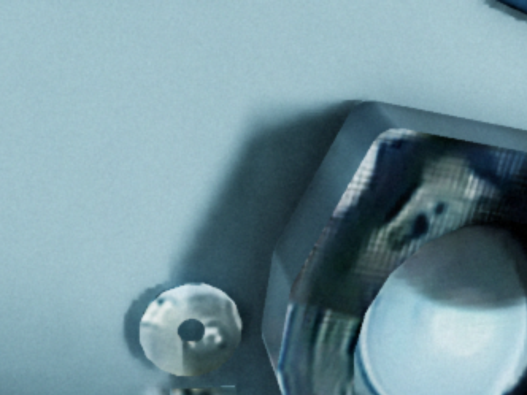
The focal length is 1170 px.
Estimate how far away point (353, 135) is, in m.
0.118
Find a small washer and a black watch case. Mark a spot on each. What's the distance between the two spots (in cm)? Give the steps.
Small washer: at (194, 362), depth ~ 12.7 cm
Black watch case: at (421, 287), depth ~ 12.9 cm
Offset across the image ~ 2.6 cm
Depth offset = 12.9 - 12.7 = 0.2 cm
Distance = sqrt(offset across the image**2 + depth offset**2) = sqrt(2.6**2 + 0.2**2) = 2.6 cm
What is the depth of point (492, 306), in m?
0.133
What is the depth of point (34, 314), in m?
0.122
